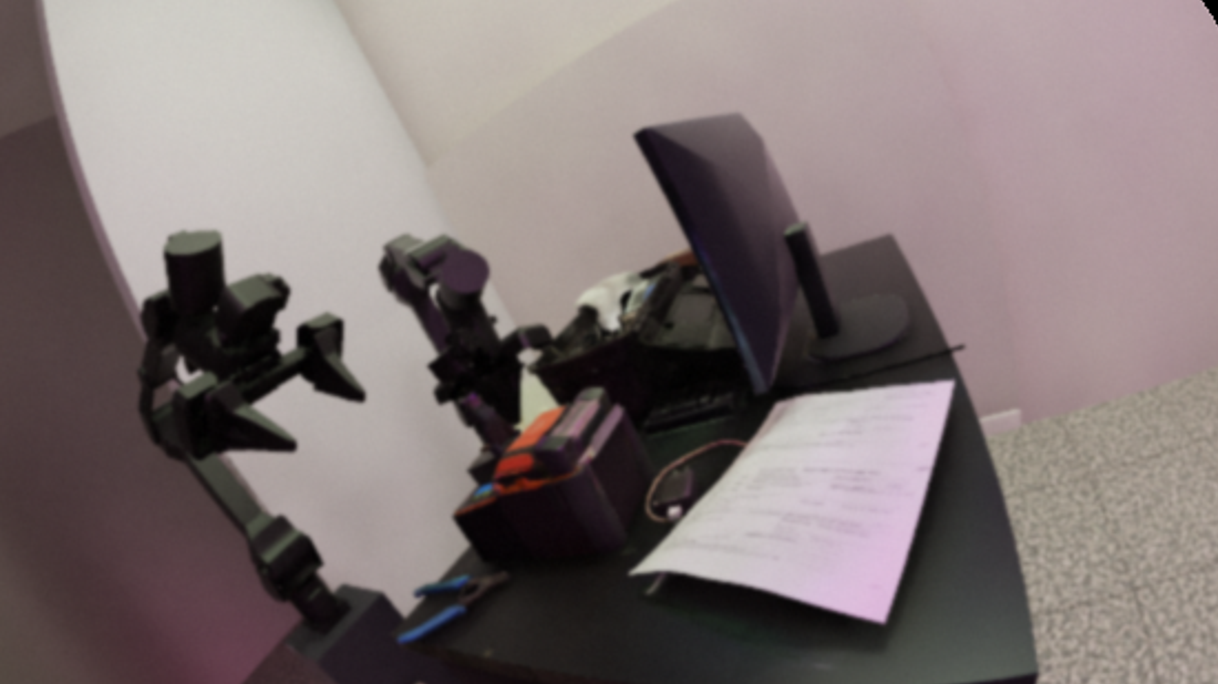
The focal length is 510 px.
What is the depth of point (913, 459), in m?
0.336
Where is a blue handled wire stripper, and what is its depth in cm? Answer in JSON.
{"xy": [494, 581], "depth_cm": 51.9}
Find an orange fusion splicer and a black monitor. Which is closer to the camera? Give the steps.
Orange fusion splicer: pixel (579, 443), depth ~ 48.8 cm
Black monitor: pixel (767, 240), depth ~ 55.2 cm
Depths: 48.8 < 55.2
Answer: orange fusion splicer
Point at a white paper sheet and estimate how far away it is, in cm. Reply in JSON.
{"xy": [844, 494], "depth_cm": 34.4}
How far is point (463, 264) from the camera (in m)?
0.569
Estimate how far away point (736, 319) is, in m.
0.486
